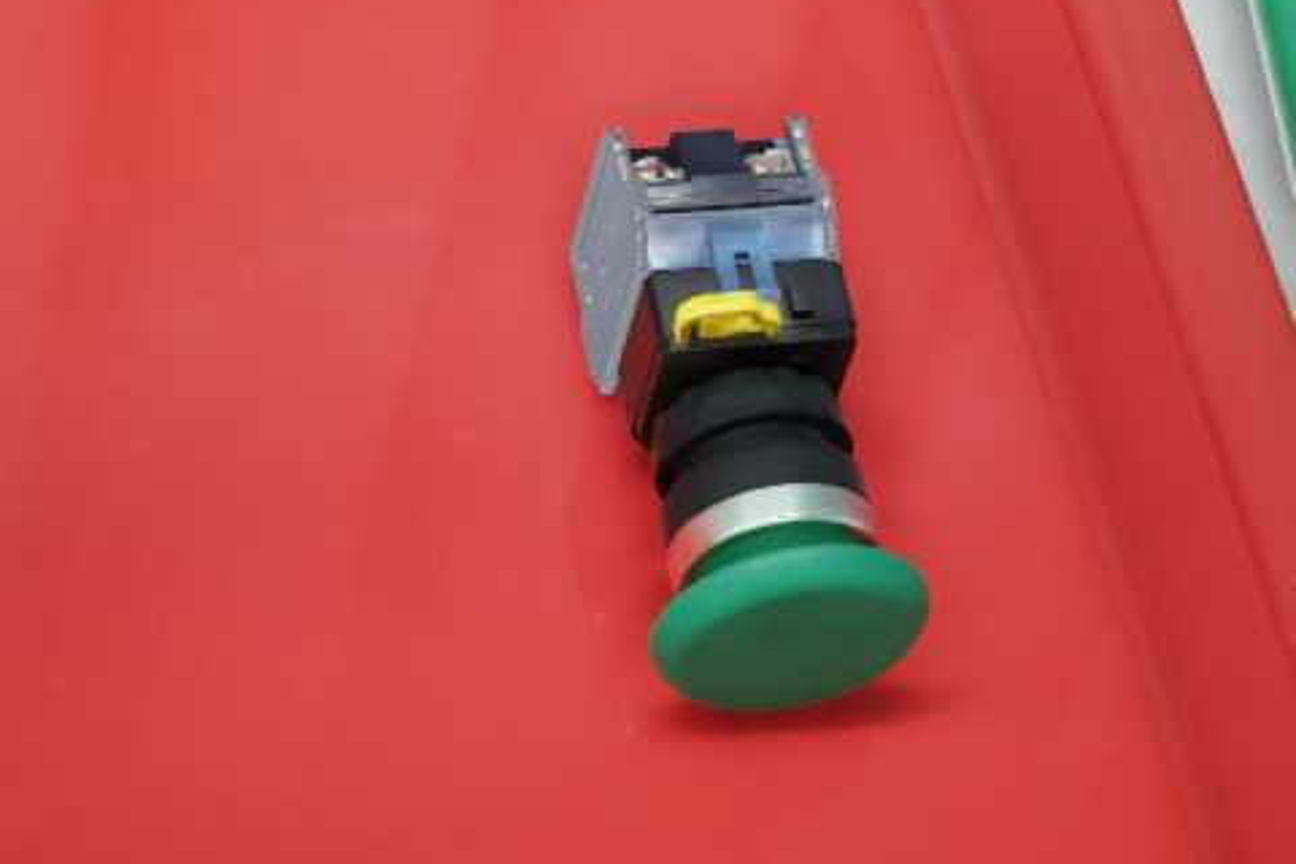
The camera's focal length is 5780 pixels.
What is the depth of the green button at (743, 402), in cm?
77.8
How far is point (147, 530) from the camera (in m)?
0.772
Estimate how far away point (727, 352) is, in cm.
76.2
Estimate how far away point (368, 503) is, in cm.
78.0
